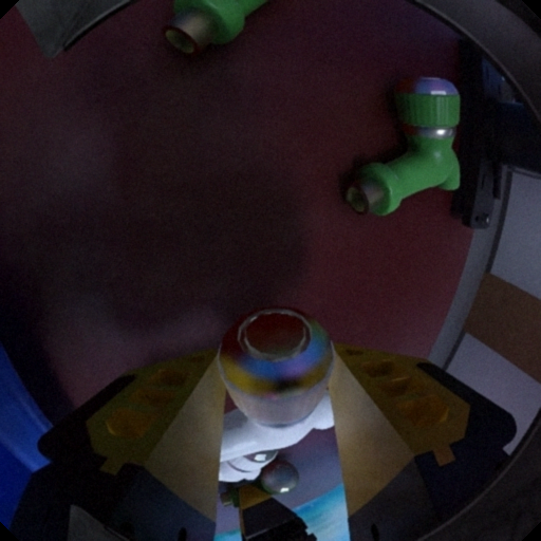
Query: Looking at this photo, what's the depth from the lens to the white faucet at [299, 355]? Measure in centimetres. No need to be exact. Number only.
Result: 7
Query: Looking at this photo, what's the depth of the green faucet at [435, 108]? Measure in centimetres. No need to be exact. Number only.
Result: 10
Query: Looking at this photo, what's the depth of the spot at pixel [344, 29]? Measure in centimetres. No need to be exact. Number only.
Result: 9
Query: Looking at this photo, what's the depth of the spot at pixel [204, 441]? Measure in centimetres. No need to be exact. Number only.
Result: 6
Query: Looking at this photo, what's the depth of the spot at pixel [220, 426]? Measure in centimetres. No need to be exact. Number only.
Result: 8
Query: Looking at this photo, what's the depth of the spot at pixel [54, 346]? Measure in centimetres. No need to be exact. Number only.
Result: 9
